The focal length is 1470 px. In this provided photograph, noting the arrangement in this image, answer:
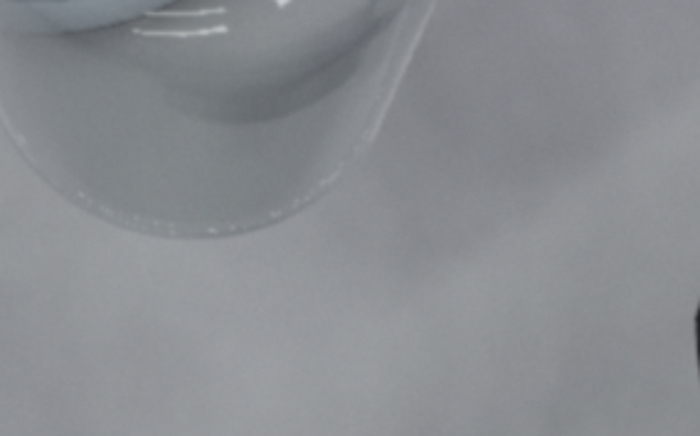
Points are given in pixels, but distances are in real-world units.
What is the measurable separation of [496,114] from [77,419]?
140mm

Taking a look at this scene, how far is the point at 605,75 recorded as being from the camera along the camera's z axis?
41.3cm

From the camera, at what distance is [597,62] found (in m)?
0.413

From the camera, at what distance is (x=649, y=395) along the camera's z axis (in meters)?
0.398

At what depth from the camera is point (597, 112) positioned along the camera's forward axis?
411 mm

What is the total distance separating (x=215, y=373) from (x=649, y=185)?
13.1 cm

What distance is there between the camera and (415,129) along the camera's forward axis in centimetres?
40.3

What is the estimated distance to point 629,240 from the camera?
0.405 meters

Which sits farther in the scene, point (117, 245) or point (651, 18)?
point (651, 18)

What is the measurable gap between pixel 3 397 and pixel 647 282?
0.574ft

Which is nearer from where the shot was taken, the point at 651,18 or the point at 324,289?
the point at 324,289

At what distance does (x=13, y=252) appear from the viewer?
1.262ft

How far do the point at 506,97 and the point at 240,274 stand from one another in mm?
89

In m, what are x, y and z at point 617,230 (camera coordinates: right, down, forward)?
(0.074, 0.003, 0.405)

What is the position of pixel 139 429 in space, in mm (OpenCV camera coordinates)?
(-54, 55, 380)

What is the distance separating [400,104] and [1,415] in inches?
5.28

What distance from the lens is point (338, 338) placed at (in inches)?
15.37

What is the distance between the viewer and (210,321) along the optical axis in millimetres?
387

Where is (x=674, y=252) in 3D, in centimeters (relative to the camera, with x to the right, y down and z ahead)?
(9.0, 1.0, 40.6)

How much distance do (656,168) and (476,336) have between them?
0.231ft
